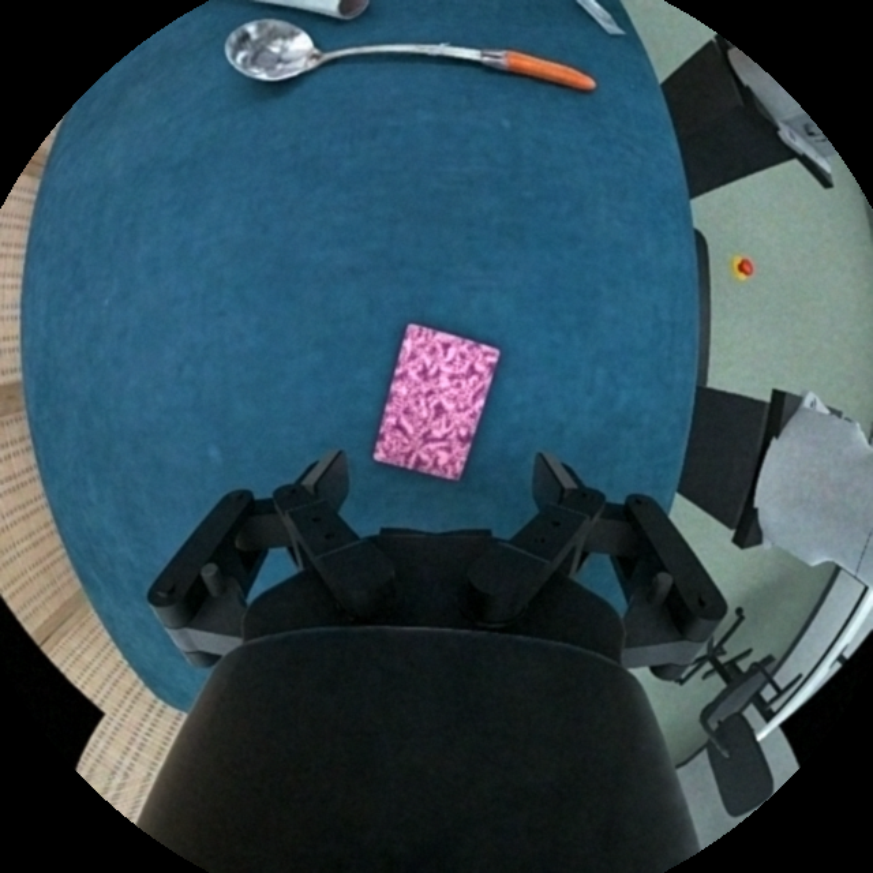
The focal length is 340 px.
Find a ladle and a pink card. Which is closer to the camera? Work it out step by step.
Ladle: pixel (528, 63), depth ≈ 13.1 cm
Pink card: pixel (430, 435), depth ≈ 21.0 cm
Depths: 13.1 < 21.0
Closer to the camera: ladle
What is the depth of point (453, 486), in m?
0.226
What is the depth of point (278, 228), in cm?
17.6
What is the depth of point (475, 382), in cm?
20.2
